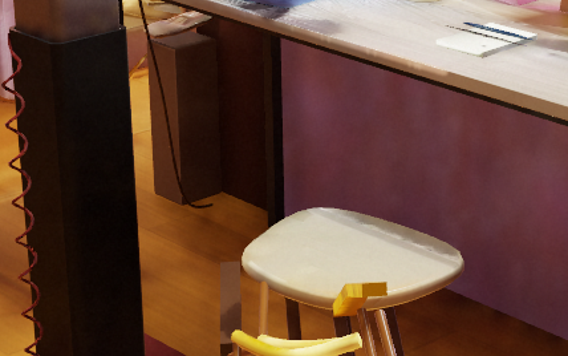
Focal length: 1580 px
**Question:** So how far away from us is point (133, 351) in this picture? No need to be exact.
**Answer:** I'd say 3.0 meters.

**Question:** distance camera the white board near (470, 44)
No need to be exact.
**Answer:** That's 2.7 meters.

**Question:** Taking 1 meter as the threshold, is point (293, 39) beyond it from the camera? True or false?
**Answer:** True.

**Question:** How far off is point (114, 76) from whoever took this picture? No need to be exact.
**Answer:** Roughly 2.8 meters from the viewpoint.

